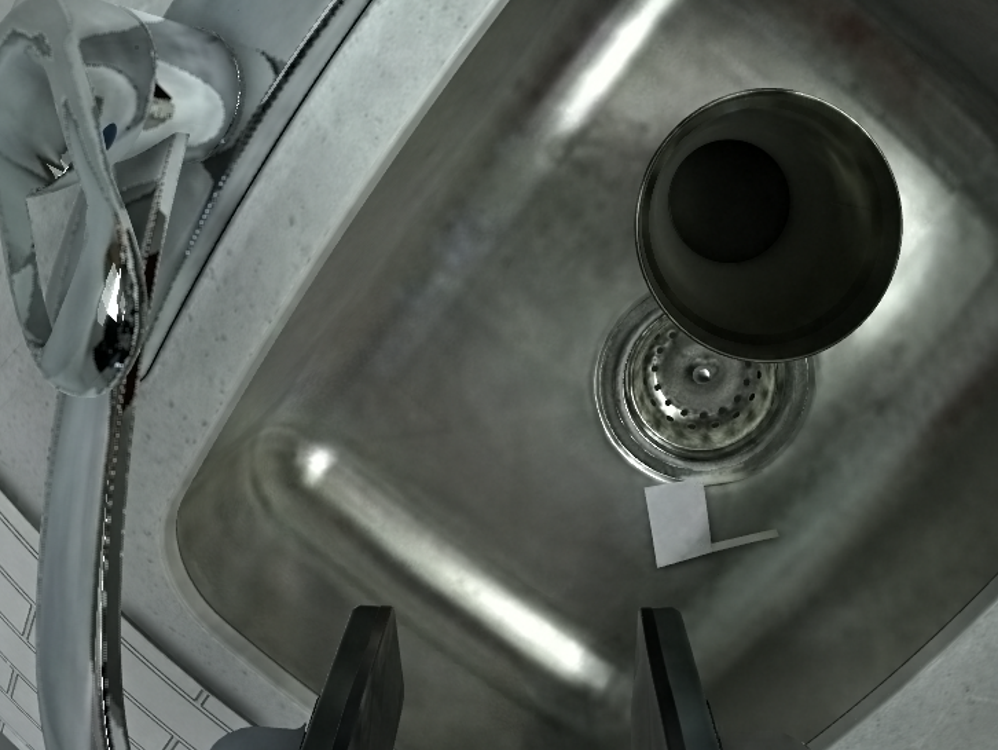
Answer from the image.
The depth at the tap handle is 12 cm.
Centering the claw on the tap handle means moving it 11 cm left and 10 cm up.
Moving straight along its axis, the tool tip reaches the level of the tumbler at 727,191 after 25 cm.
Out of the spot at 947,584 and the spot at 150,277, the TCP is closer to the spot at 150,277.
